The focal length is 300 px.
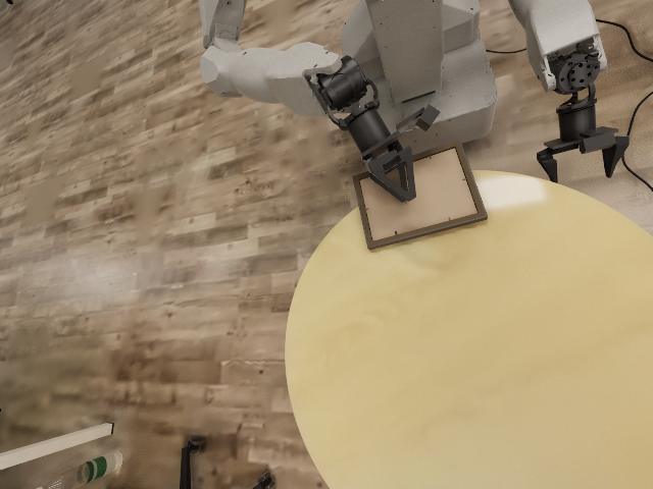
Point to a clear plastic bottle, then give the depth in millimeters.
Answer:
(84, 476), 1369 millimeters

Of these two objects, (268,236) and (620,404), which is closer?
(620,404)

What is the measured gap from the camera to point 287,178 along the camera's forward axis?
1576 mm

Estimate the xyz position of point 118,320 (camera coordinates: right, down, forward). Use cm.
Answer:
(-125.0, 45.8, 179.6)

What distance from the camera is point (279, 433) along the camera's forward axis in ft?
4.153

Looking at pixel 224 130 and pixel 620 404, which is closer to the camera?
pixel 620 404

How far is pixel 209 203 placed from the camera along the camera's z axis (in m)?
1.747

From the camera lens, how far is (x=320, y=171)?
150.7 centimetres

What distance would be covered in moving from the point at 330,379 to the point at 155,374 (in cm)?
147.4

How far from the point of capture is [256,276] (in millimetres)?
1500

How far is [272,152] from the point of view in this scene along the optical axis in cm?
165.8

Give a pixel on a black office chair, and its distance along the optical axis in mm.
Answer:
(186, 481), 1228 mm

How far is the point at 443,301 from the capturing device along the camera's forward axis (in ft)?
1.617

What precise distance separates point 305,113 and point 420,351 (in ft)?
1.559

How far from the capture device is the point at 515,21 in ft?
4.302

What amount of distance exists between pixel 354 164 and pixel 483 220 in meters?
1.015

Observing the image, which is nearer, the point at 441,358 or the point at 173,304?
the point at 441,358

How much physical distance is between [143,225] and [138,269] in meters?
0.288

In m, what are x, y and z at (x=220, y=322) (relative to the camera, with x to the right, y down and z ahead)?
(-0.536, 0.396, 1.515)
